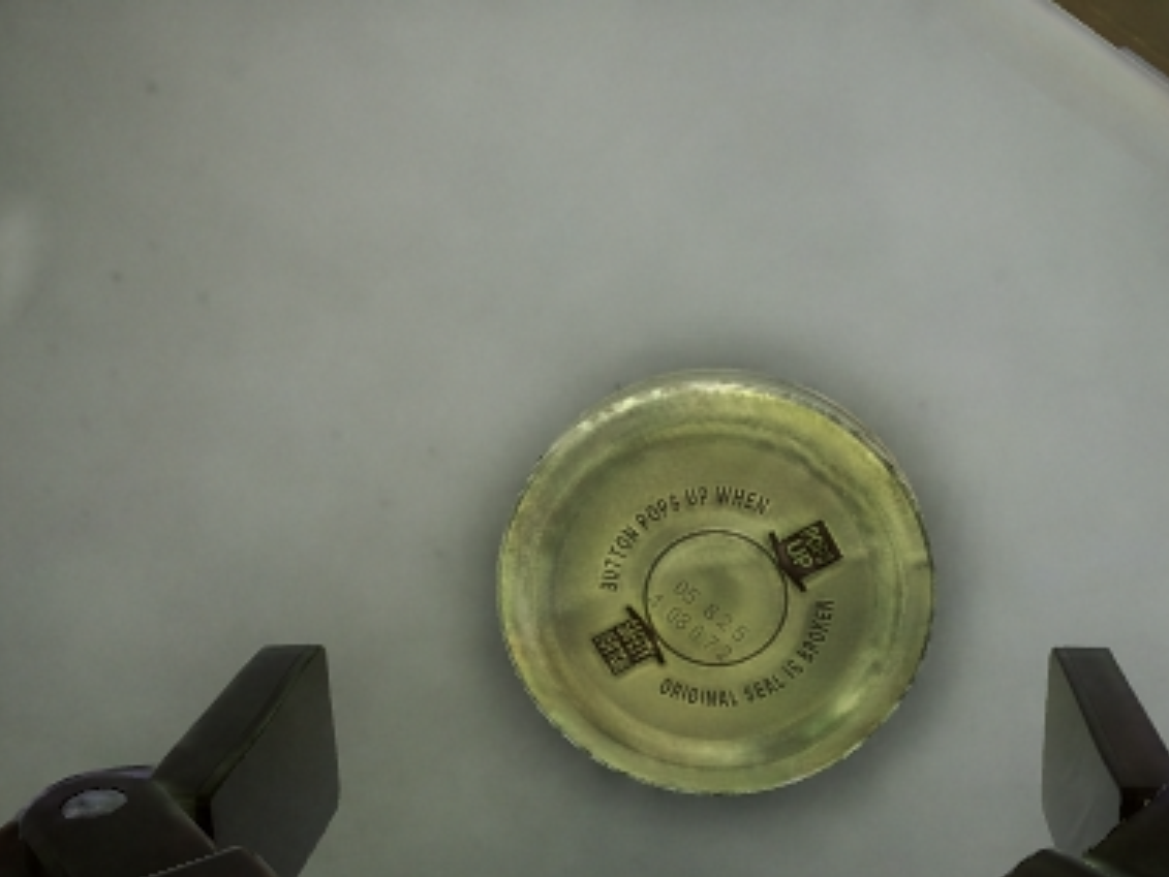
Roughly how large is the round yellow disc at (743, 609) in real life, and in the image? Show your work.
True size ≈ 6.6 cm
Edges: (564, 430), (871, 737)
Size in the image = √((871 - 564)² + (737 - 430)²) = 434 px
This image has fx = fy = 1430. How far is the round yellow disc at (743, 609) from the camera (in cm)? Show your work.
Depth = focal length × true size / size in the image = 1430 × 6.6 / 434 = 21.7 cm
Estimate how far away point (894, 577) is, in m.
0.212
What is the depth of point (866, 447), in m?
0.206
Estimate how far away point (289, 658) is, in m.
0.161
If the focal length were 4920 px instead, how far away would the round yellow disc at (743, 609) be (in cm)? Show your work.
Depth = focal length × true size / size in the image = 4920 × 6.6 / 434 = 74.8 cm
